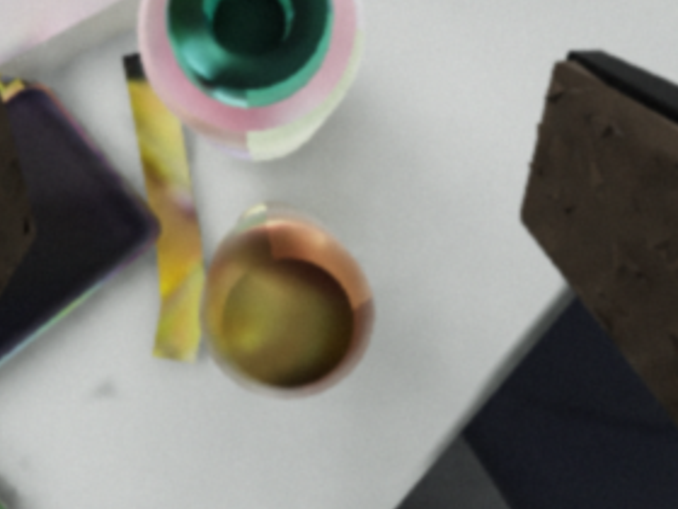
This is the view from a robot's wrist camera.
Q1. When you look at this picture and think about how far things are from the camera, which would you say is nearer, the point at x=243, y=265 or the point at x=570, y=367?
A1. the point at x=243, y=265

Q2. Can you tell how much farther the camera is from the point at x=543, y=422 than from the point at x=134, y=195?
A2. approximately 54.2 cm

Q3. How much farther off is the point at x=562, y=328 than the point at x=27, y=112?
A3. approximately 48.7 cm

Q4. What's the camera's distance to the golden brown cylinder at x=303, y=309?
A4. approximately 10.9 cm

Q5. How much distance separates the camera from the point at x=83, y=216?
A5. approximately 19.2 cm

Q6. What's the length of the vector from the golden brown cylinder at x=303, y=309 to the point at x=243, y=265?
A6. approximately 1.4 cm

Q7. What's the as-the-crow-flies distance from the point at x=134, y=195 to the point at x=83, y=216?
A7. approximately 2.0 cm

